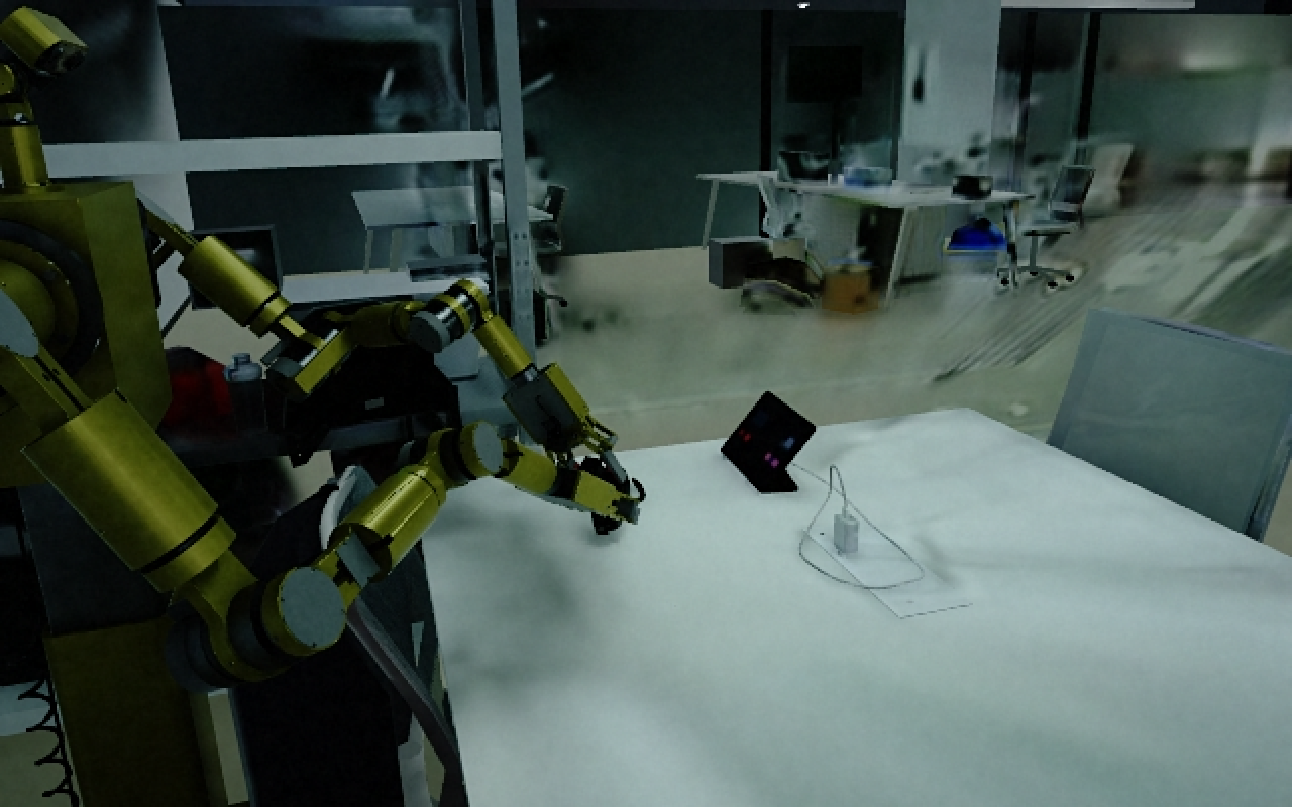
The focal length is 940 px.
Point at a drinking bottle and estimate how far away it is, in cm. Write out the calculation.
Position in the image: (253, 404)
Edge pixels: (240, 353), (248, 435)
Size in pixels = √((248 - 240)² + (435 - 353)²) = 82 px
Real size ≈ 18.8 cm
Distance = focal length · real size / size in pixels = 940 · 18.8 / 82 = 215.5 cm
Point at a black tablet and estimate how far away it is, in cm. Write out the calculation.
Position in the image: (768, 438)
Edge pixels: (749, 481), (801, 415)
Size in pixels = √((801 - 749)² + (481 - 415)²) = 84 px
Real size ≈ 14.9 cm
Distance = focal length · real size / size in pixels = 940 · 14.9 / 84 = 166.7 cm
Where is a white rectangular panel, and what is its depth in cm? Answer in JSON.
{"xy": [915, 600], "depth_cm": 125.9}
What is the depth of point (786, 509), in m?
1.559
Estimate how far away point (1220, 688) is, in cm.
105.6
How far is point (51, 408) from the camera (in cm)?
71.3
